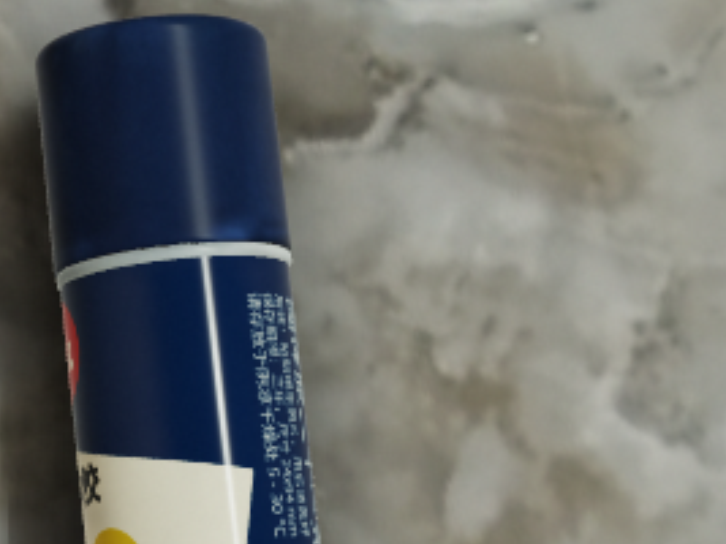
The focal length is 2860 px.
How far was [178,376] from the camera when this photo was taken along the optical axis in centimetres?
30.0

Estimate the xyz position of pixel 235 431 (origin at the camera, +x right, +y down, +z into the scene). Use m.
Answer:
(-0.013, 0.017, 0.301)

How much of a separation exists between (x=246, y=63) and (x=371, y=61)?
0.03 metres

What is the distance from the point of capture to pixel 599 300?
1.090 ft

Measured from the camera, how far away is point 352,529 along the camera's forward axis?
0.33 m

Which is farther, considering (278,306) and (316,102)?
(316,102)

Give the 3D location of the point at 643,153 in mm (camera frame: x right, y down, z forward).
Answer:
(33, -14, 336)

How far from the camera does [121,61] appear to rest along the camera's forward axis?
1.003 ft

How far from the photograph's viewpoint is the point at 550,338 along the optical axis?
0.33 m

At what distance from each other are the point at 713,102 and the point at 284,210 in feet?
0.19

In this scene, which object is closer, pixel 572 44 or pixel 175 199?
pixel 175 199

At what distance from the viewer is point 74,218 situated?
307mm

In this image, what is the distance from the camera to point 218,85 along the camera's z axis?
12.09 inches

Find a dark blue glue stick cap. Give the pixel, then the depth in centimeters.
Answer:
(180, 156), 30.4 centimeters

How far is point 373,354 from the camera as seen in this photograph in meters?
0.33

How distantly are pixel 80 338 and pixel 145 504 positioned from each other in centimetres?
2.0
